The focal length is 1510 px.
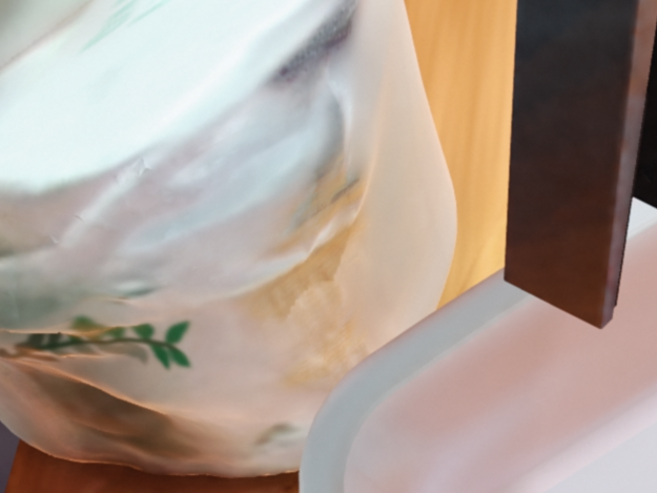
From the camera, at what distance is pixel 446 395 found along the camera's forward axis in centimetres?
39.8

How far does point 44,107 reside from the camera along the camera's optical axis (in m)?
0.33

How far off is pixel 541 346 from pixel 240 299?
0.09 metres

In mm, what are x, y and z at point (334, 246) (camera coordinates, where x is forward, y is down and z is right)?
(394, 0, 2)

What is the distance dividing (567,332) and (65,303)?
0.468 feet

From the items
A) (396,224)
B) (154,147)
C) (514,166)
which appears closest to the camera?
(514,166)

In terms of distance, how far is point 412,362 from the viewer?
0.39 meters

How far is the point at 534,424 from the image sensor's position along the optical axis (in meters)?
0.42

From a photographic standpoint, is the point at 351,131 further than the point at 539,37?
Yes

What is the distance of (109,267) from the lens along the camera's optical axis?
12.91 inches

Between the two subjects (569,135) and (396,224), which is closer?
(569,135)

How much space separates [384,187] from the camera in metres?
0.41

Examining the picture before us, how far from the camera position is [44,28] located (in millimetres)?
352

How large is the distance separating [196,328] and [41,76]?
0.229 feet

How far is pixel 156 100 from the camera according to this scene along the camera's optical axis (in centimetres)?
32.2

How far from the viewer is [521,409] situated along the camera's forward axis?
417 millimetres

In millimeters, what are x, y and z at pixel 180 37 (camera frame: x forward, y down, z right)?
(336, -46, -33)

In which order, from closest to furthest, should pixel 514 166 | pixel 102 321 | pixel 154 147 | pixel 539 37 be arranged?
pixel 539 37 → pixel 514 166 → pixel 154 147 → pixel 102 321

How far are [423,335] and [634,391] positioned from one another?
0.08 m

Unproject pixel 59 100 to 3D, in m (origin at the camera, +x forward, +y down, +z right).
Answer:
(0.331, -0.032, -0.058)

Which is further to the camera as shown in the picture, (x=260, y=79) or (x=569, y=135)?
(x=260, y=79)

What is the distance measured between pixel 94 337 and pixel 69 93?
6.1cm

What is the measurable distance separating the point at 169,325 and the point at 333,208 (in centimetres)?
4.9
